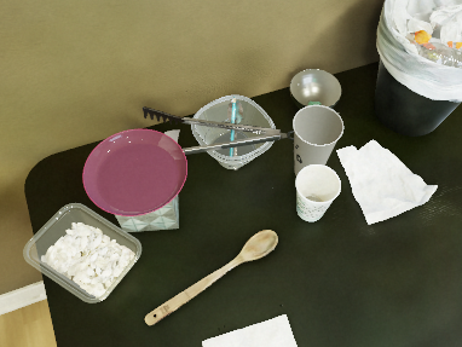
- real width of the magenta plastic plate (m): 0.186
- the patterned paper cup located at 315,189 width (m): 0.089
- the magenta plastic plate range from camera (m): 0.844
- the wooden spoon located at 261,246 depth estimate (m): 0.924
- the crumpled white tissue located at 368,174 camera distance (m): 1.027
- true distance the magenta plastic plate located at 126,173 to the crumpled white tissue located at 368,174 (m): 0.522
